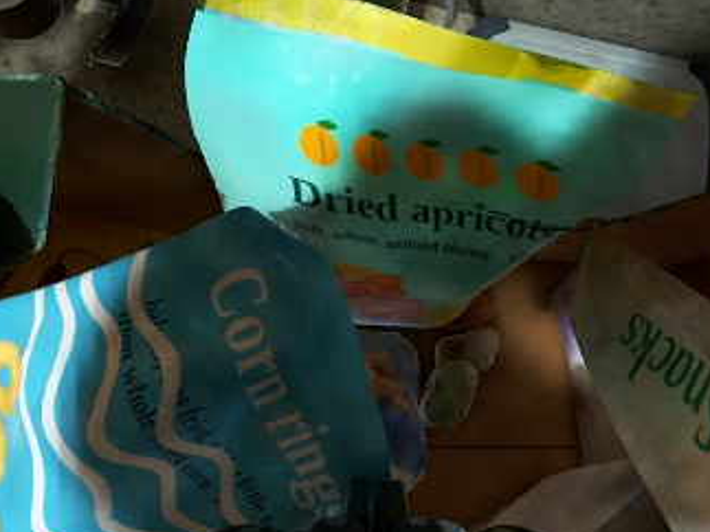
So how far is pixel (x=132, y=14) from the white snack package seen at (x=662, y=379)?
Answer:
Looks like 483 millimeters.
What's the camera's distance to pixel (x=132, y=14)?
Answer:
Maybe 472 millimeters.
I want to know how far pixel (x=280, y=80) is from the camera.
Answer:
Its depth is about 264 millimeters.
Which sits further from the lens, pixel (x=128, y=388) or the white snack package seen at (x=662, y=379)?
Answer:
The white snack package seen at (x=662, y=379), by depth.
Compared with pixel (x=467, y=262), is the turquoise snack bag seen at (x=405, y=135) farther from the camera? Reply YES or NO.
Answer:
NO
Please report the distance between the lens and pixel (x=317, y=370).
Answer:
161 millimeters from the camera.
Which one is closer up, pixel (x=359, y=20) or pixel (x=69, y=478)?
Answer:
Pixel (x=69, y=478) is closest.
